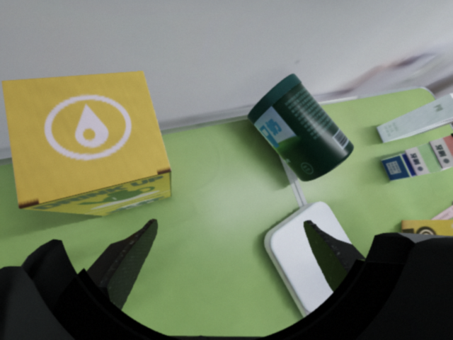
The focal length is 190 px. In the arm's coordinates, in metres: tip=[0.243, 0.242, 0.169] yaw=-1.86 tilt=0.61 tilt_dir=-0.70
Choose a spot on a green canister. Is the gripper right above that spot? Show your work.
Green canister: pixel (279, 90)
Spot straight below the gripper: (200, 218)
Gap right in the picture ~ 0.098 m
Gap up in the picture ~ 0.185 m
Picture right, in the arm's axes = (cos(yaw), sin(yaw)) = (cos(-1.86), sin(-1.86)) = (-0.285, -0.958)
Picture up, in the arm's axes = (-sin(yaw), cos(yaw)) = (0.958, -0.285)
Move = gap right * picture right + gap up * picture up = 0.098 * (-0.285, -0.958) + 0.185 * (0.958, -0.285) = (0.149, -0.147) m
New position = tip + move = (0.243, 0.242) + (0.149, -0.147) = (0.392, 0.095) m
Length of the move = sqrt(0.149**2 + (-0.147)**2) = 0.209 m
Lined up (within 0.02 m)? 0.209 >= 0.02, so no
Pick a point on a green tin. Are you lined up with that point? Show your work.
Green tin: pixel (320, 144)
Spot straight below the gripper: (200, 218)
Gap right in the picture ~ 0.165 m
Gap up in the picture ~ 0.107 m
Picture right, in the arm's axes = (cos(yaw), sin(yaw)) = (cos(-1.86), sin(-1.86)) = (-0.285, -0.958)
Picture up, in the arm's axes = (-sin(yaw), cos(yaw)) = (0.958, -0.285)
Move = gap right * picture right + gap up * picture up = 0.165 * (-0.285, -0.958) + 0.107 * (0.958, -0.285) = (0.055, -0.189) m
New position = tip + move = (0.243, 0.242) + (0.055, -0.189) = (0.298, 0.053) m
Length of the move = sqrt(0.055**2 + (-0.189)**2) = 0.197 m
Lined up (within 0.02 m)? 0.197 >= 0.02, so no
